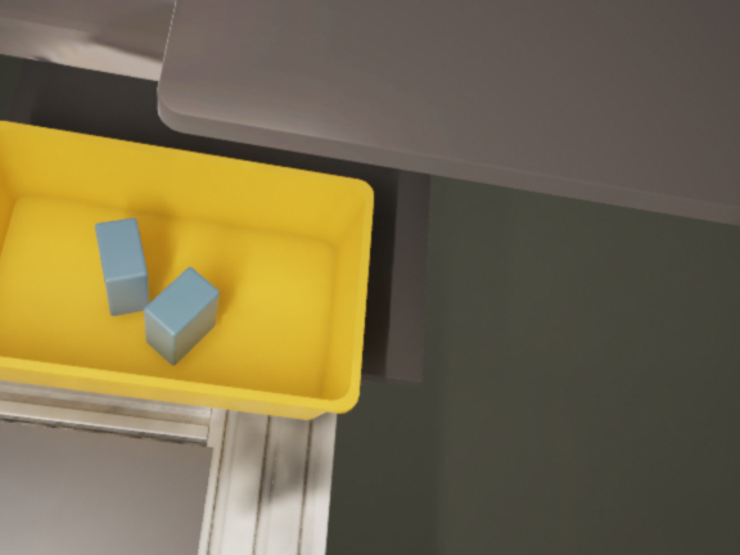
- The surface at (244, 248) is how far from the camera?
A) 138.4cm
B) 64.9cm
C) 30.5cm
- B
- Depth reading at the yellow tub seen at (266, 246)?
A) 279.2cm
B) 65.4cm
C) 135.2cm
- B
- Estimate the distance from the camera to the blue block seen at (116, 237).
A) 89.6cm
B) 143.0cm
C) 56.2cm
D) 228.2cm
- C
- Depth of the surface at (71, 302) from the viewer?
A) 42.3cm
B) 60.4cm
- B
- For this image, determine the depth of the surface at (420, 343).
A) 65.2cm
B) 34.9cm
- A
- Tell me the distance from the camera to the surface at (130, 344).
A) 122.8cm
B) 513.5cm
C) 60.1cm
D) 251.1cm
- C
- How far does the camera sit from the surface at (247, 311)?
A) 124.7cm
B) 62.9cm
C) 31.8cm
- B
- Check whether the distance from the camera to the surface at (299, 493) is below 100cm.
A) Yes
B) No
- A
